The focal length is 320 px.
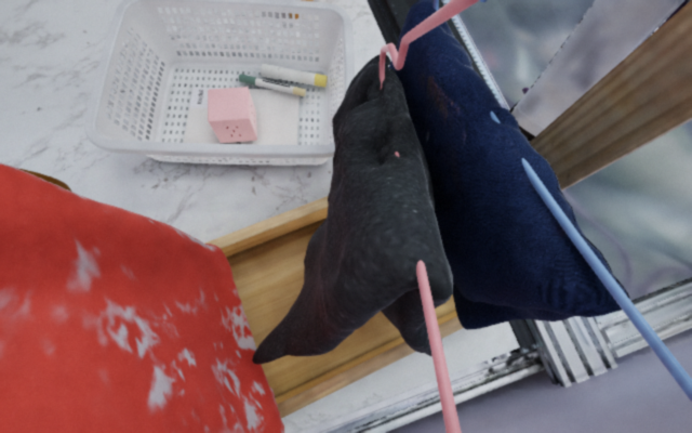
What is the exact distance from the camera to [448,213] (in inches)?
8.34

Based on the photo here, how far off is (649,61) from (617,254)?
46.6 centimetres

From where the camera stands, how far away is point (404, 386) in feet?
1.430

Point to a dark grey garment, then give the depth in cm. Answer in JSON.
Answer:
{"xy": [374, 221], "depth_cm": 15.0}

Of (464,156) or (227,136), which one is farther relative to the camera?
(227,136)

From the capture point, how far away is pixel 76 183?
1.625ft

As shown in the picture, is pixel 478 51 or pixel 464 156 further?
pixel 478 51

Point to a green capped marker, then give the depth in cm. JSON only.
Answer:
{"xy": [282, 88], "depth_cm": 55.0}

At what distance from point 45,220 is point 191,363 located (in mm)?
118

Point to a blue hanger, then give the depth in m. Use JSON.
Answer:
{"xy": [665, 355], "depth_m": 0.103}

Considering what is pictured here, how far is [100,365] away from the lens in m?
0.148

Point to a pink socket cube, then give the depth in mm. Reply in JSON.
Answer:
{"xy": [230, 125], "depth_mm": 480}

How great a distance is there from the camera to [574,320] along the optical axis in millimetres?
479

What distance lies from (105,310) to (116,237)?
0.157 feet

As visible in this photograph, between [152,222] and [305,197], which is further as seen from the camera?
[305,197]

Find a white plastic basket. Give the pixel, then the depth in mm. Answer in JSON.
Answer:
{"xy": [128, 15], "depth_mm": 476}

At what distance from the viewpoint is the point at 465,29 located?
0.640 m

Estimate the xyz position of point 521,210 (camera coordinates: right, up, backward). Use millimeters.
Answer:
(84, 3, -153)

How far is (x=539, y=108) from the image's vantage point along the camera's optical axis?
0.372m

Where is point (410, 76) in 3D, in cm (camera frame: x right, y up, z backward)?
(4.8, 10.5, -23.9)

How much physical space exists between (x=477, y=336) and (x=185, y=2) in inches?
26.08

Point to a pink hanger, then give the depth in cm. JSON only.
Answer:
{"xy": [443, 390], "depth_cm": 9.7}

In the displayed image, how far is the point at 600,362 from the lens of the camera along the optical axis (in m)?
0.463
